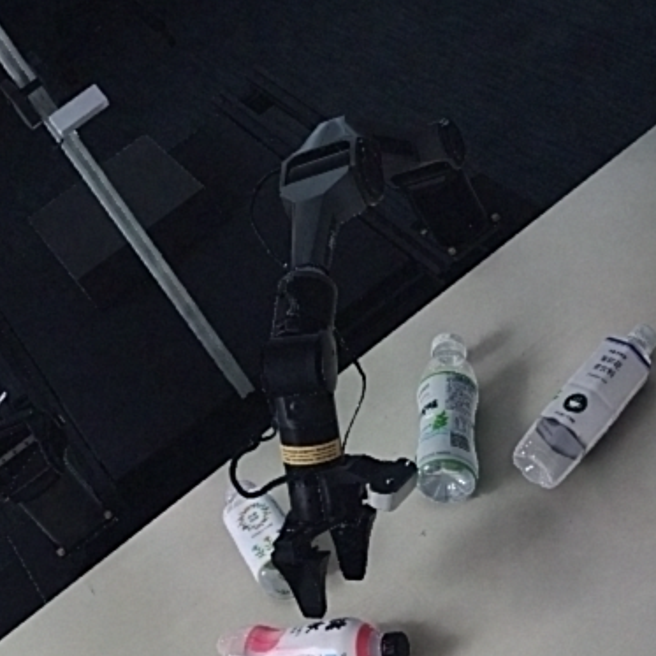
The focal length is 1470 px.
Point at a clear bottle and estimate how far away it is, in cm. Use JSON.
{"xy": [575, 430], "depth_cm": 149.7}
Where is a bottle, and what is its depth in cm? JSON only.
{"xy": [331, 655], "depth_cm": 141.4}
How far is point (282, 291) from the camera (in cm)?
135.5
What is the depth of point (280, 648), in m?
1.45
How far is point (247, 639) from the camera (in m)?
1.47
